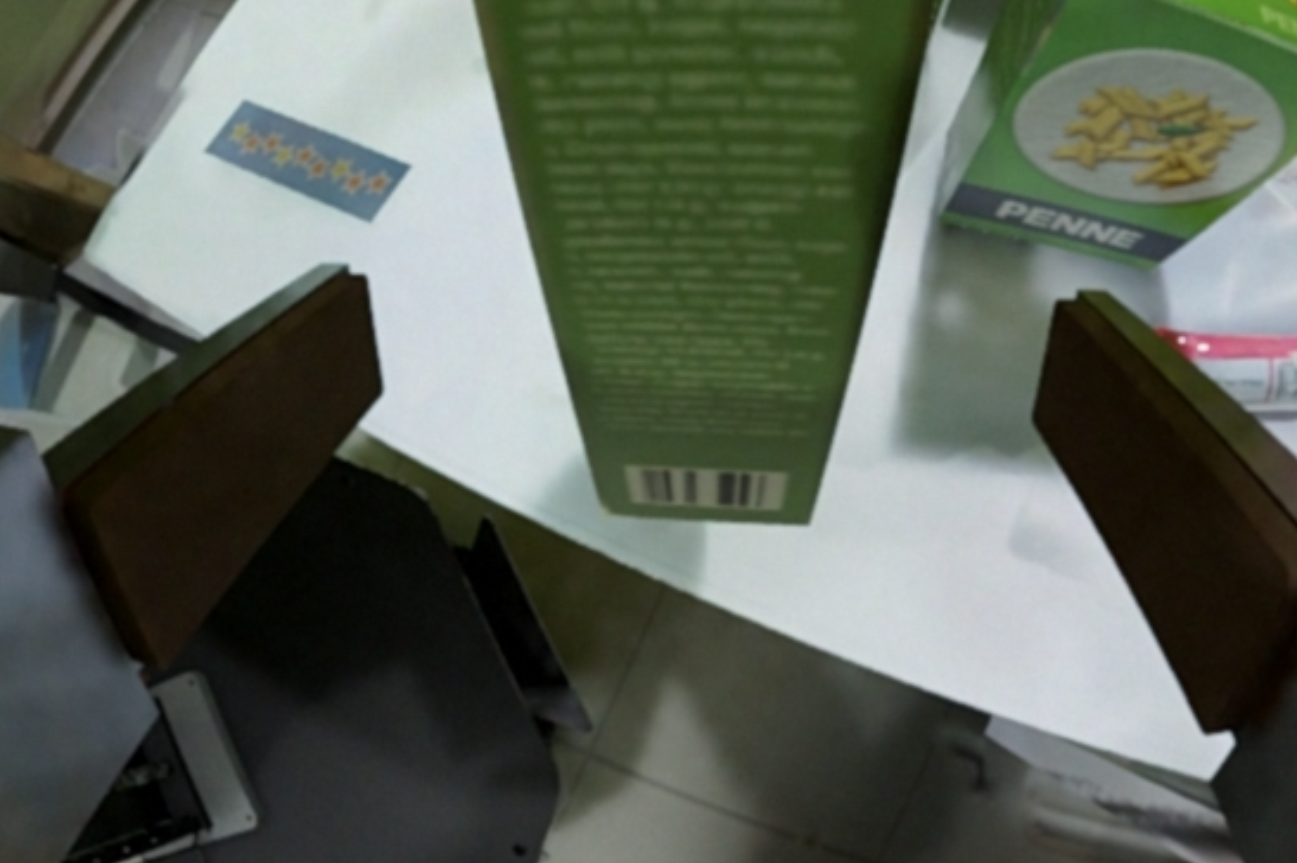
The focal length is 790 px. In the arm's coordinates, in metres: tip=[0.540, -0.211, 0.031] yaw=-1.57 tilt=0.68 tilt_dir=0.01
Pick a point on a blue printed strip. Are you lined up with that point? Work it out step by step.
Blue printed strip: at (333, 179)
Spot straight below the gripper: (711, 398)
Gap right in the picture: about -0.171 m
Gap up in the picture: about 0.118 m
Picture right, in the arm's axes = (cos(yaw), sin(yaw)) = (cos(-1.57), sin(-1.57)) = (0.001, -1.000)
Picture up, in the arm's axes = (-sin(yaw), cos(yaw)) = (1.000, 0.001)
Move = gap right * picture right + gap up * picture up = -0.171 * (0.001, -1.000) + 0.118 * (1.000, 0.001) = (0.118, 0.171) m
New position = tip + move = (0.540, -0.211) + (0.118, 0.171) = (0.658, -0.040) m
Length of the move = sqrt(0.118^2 + 0.171^2) = 0.208 m
Lined up (within 0.02 m)? 0.208 >= 0.02, so no
